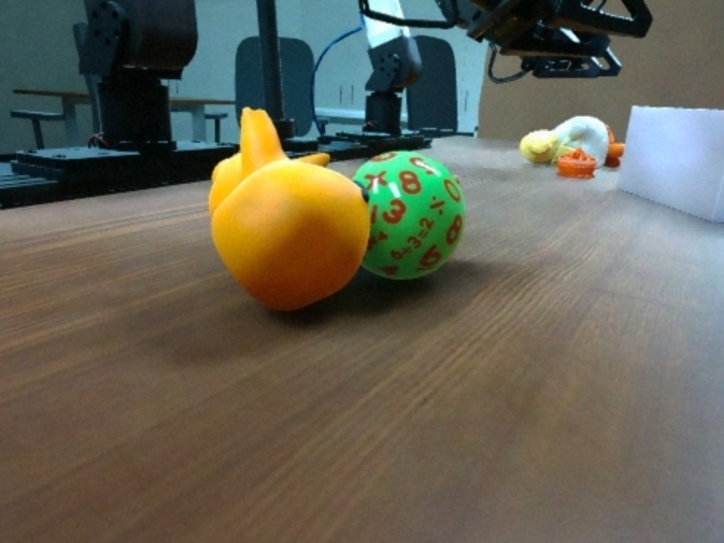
3D distance between the open container located at (707,159) and the orange yellow dinosaur toy located at (302,255)	44.6 cm
distance between the spot at pixel (605,25) and the spot at pixel (459,165)	44.9 cm
the orange yellow dinosaur toy located at (302,255) distance from viewpoint	21.5 cm
camera-to-spot at pixel (504,530) distance	12.4 cm
the open container located at (707,159) camera distance	49.6 cm
